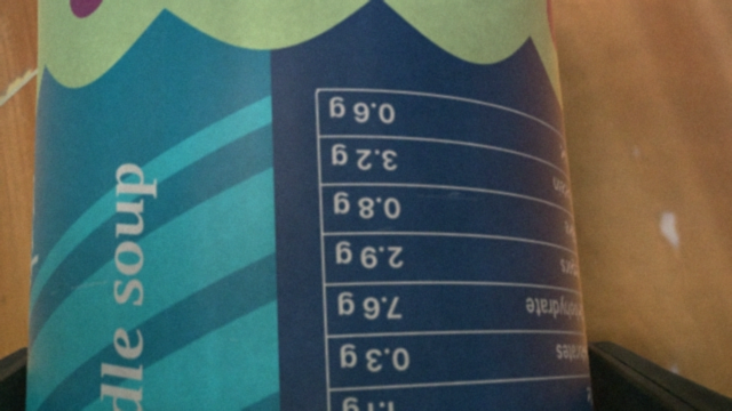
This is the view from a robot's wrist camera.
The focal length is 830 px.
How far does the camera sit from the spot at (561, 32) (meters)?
0.168 m
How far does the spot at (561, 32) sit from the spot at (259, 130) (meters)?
0.092 m
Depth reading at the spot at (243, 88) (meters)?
0.098 m
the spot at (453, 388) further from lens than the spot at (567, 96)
nope
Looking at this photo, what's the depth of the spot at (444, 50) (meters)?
0.104 m
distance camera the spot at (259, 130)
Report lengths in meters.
0.097 m
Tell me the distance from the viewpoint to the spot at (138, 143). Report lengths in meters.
0.100 m
